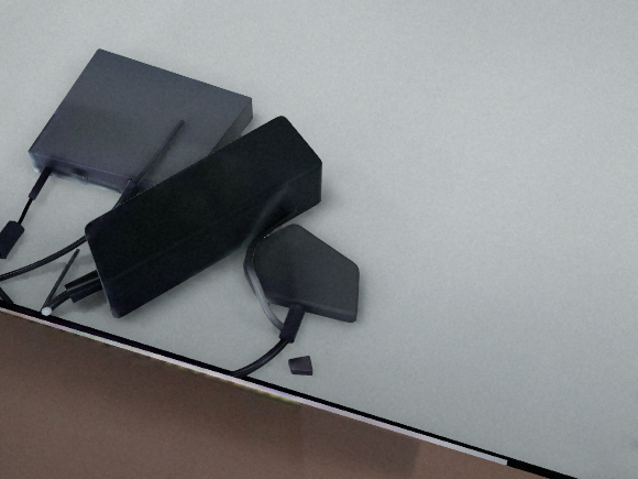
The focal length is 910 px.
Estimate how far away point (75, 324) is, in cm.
73.3
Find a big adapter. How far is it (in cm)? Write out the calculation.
Location: (172, 213)
Edge pixels: (98, 274), (313, 150)
Size in pixels = sqrt((313 - 98)^2 + (274 - 150)^2) = 248 px
Physical size: about 20.7 cm
Depth = focal length * physical size / size in pixels = 910 * 20.7 / 248 = 76.0 cm
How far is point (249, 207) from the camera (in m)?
0.753
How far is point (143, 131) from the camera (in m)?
0.833
